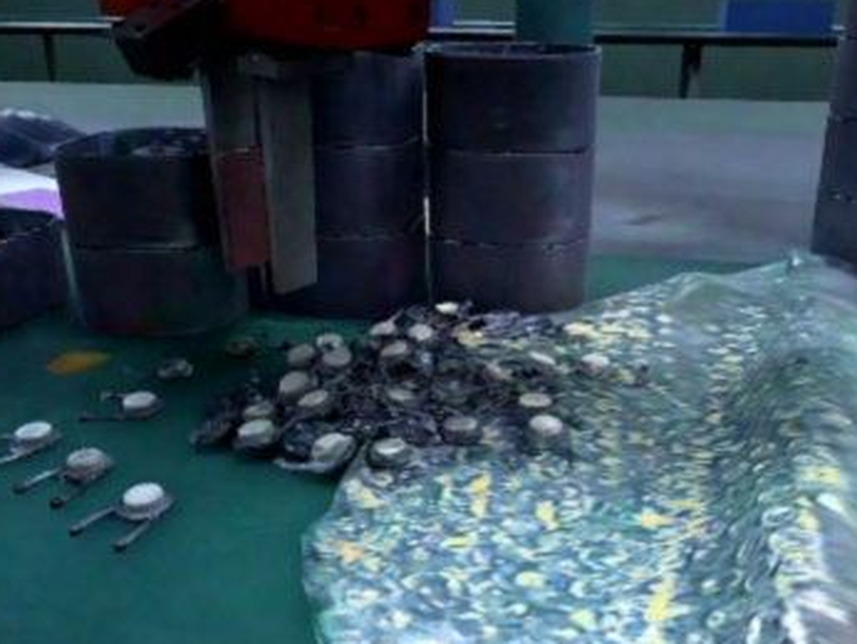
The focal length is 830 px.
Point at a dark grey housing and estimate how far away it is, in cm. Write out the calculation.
Location: (461, 100)
Endpoints: (426, 97), (599, 97)
Apparent span = 599 - 426 = 173 px
Physical span ≈ 7.8 cm
Depth = focal length * physical span / apparent span = 830 * 7.8 / 173 = 37.4 cm
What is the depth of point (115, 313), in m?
0.387
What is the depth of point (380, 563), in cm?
22.8
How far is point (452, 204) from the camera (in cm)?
38.5
